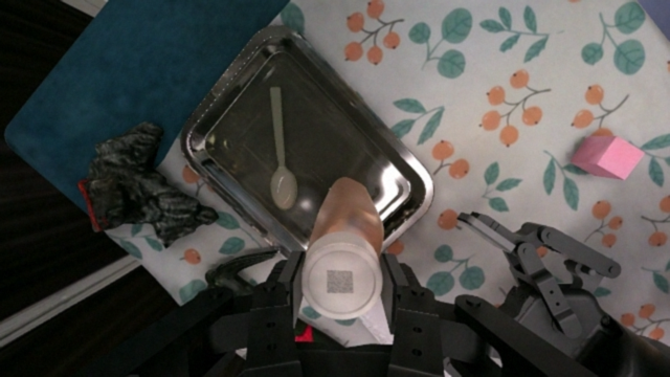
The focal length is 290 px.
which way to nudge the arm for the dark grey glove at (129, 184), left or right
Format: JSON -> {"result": "left"}
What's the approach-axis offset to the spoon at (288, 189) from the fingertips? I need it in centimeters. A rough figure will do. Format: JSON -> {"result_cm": 19}
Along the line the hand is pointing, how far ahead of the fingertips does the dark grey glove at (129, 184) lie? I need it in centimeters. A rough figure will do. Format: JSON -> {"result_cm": 17}
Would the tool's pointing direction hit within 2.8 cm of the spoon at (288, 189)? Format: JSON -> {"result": false}
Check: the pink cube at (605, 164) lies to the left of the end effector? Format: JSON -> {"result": false}
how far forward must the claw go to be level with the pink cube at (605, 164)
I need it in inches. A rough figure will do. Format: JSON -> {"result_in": 6}
